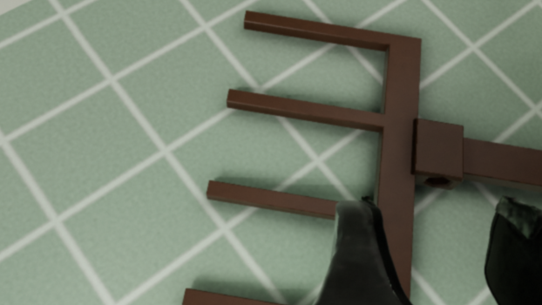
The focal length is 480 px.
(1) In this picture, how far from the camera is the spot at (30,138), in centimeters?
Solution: Depth: 18.7 centimeters.
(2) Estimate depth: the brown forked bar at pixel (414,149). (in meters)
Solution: Roughly 0.188 meters from the viewpoint.
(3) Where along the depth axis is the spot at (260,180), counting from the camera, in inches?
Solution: Roughly 7.5 inches from the viewpoint.
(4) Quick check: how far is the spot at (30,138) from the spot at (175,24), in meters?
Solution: Around 0.077 meters.
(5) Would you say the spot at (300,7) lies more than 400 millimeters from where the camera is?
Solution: No.
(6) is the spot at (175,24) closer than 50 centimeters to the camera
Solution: Yes.
